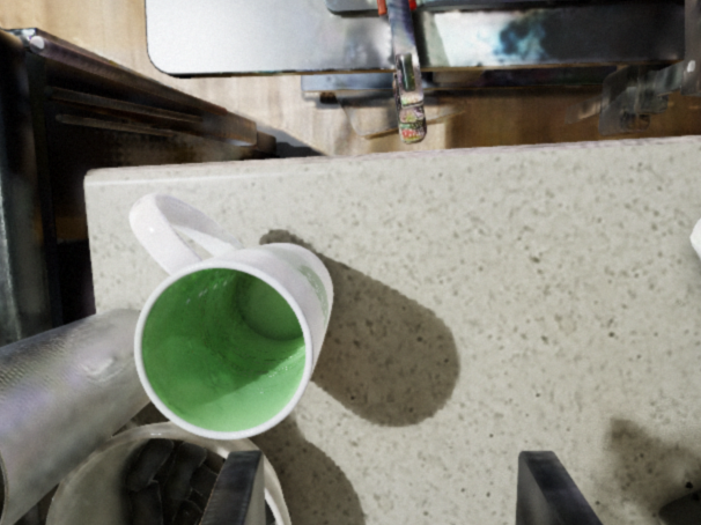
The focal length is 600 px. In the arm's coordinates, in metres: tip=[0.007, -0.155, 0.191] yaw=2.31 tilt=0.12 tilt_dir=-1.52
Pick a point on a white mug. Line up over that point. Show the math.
White mug: pixel (244, 325)
Where the gripper would land: (395, 273)
Offset right in the picture ≈ -0.104 m
Offset up in the picture ≈ -0.037 m
Picture right, in the arm's axes = (cos(yaw), sin(yaw)) = (cos(2.31), sin(2.31)) = (-0.674, 0.739)
Picture up, in the arm's axes = (-sin(yaw), cos(yaw)) = (-0.739, -0.674)
Move = offset right × picture right + offset up × picture up = -0.104 × (-0.674, 0.739) + (-0.037) × (-0.739, -0.674) = (0.097, -0.052) m
New position = tip + move = (0.007, -0.155) + (0.097, -0.052) = (0.104, -0.207) m
Distance to move = √(0.097² + (-0.052)²) = 0.110 m
Lined up before moving (within 0.02 m)? 0.110 ≥ 0.02, so no
